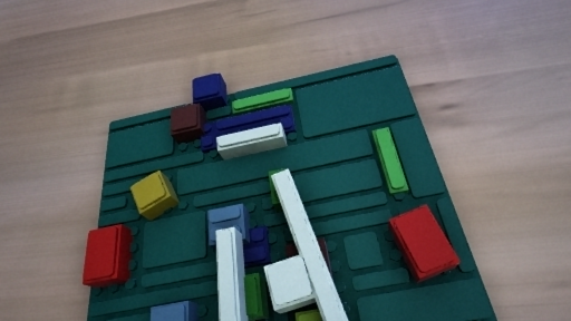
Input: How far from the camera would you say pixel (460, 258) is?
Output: I'd estimate 5.5 inches.
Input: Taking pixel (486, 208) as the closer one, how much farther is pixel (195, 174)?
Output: About 1.2 inches.
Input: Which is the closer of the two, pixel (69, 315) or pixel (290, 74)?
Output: Pixel (69, 315) is in front.
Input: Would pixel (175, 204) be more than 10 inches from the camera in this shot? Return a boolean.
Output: false
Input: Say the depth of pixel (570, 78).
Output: 6.7 inches or so.
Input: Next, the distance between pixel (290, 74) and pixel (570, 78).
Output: My estimate is 5.1 inches.
